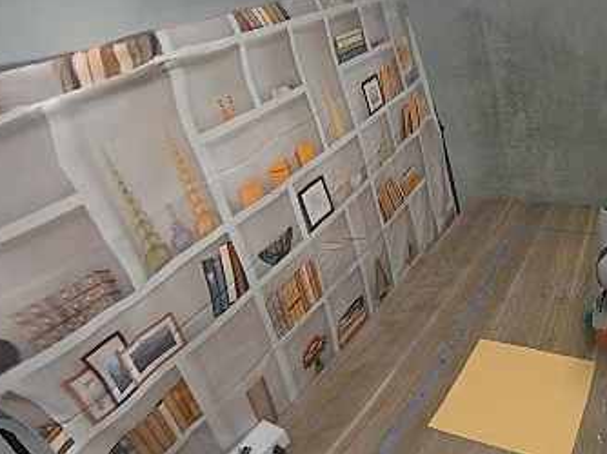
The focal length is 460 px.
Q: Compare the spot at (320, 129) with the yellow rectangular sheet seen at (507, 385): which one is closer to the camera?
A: The yellow rectangular sheet seen at (507, 385)
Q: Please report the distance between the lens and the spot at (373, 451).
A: 83.8 cm
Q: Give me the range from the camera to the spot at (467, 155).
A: 176.4 cm
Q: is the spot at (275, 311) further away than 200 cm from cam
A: No
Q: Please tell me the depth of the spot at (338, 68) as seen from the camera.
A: 111.7 cm
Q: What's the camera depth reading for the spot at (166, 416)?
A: 72.0 cm
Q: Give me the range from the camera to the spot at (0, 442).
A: 104.2 cm
